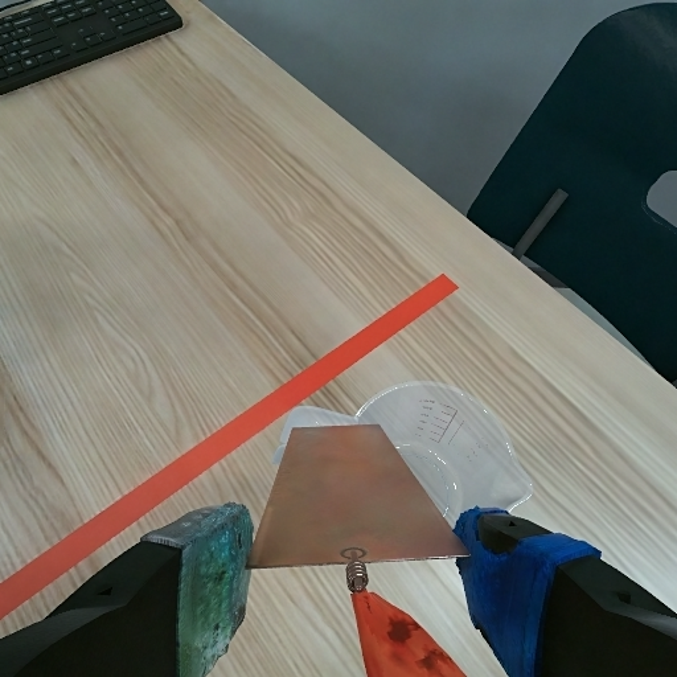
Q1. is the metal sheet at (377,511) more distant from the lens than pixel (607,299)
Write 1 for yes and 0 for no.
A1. 0

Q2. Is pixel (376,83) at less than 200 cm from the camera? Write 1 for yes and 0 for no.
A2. 1

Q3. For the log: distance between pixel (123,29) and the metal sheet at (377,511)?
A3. 67.9 cm

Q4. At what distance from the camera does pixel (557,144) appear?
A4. About 62.9 cm from the camera.

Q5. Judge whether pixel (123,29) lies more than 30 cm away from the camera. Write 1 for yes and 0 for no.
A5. 1

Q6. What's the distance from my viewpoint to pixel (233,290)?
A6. That's 42.1 cm.

